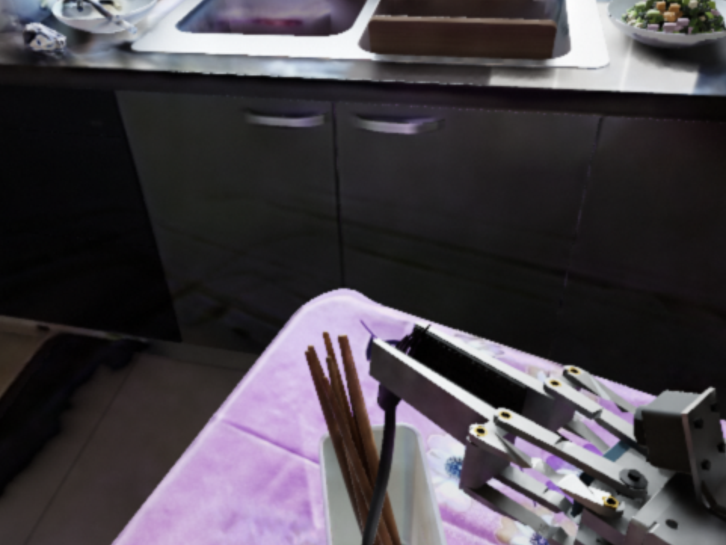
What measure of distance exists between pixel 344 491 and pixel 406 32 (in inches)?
31.33

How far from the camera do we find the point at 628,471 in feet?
0.910

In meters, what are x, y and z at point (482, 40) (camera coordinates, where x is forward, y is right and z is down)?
(1.050, 0.187, -0.373)

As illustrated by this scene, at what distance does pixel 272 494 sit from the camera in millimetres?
591

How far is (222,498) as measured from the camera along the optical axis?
1.928ft

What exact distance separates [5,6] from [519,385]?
1.315m

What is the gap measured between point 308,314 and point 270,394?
11.7 cm

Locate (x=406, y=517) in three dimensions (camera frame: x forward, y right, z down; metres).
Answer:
(0.521, 0.031, 0.185)

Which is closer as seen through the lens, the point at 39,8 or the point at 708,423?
the point at 708,423

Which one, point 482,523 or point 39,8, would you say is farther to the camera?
point 39,8

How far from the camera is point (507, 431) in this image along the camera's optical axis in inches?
11.80

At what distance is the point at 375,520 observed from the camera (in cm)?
42.4

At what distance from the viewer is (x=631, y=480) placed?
0.273m

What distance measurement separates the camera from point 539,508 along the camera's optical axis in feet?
1.914

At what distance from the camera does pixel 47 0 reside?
1293mm

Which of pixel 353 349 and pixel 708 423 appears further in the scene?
pixel 353 349

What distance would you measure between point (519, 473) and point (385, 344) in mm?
90
